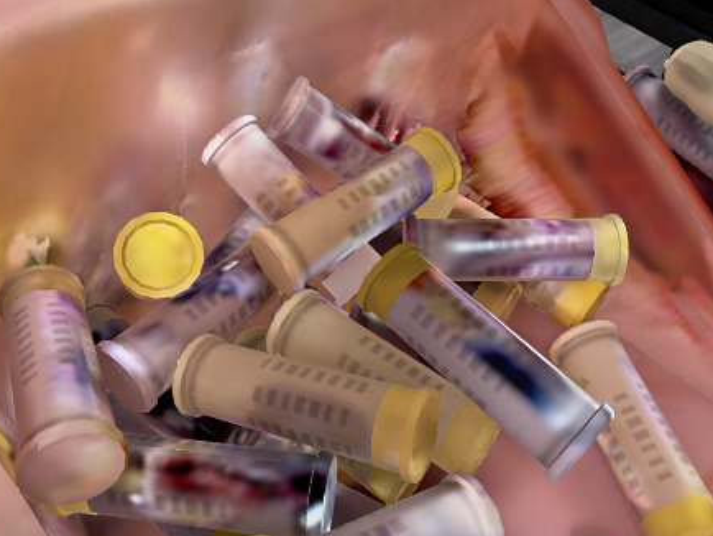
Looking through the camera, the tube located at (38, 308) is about 7.1 inches away.
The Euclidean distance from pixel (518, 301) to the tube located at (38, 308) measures 6.2 inches.
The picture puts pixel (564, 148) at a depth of 9.0 inches.
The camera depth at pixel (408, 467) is 6.2 inches.
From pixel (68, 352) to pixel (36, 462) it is 1.2 inches.
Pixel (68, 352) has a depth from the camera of 6.6 inches.
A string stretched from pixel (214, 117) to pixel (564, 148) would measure 4.7 inches.
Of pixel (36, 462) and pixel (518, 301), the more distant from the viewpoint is pixel (518, 301).
